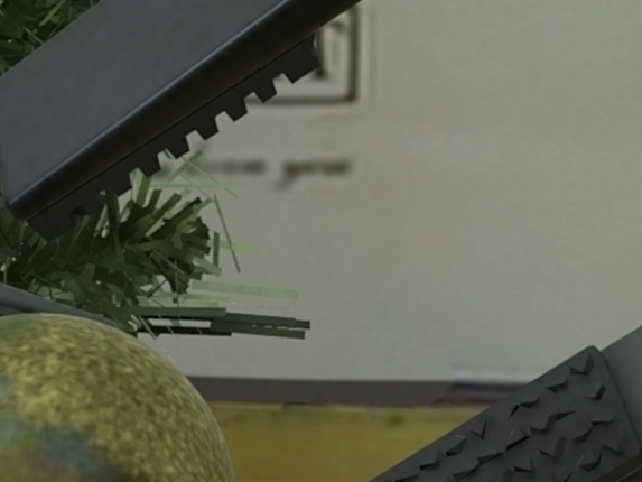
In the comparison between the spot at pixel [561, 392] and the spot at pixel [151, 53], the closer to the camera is the spot at pixel [151, 53].
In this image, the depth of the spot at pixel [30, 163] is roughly 33.2 cm.
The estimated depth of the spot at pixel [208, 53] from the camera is 32.3 cm.
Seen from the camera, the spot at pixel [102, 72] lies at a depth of 33.4 cm.
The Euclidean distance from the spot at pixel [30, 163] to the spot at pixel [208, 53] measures 2.5 cm.
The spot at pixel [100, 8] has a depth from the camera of 34.2 cm.
